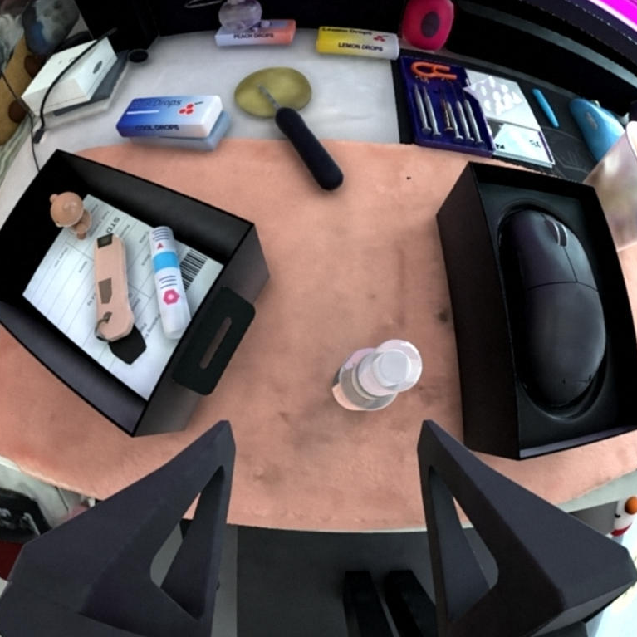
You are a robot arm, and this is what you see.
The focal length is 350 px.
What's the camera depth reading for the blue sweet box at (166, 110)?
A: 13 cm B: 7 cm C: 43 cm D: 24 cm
D

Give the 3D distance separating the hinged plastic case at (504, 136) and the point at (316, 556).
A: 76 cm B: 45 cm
A

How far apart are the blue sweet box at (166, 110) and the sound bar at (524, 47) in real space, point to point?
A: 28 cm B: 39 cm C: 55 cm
B

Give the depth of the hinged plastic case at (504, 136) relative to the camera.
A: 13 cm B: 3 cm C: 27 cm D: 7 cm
C

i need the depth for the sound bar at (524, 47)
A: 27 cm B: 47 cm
A

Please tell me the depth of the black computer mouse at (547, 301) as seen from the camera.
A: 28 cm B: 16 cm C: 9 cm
B

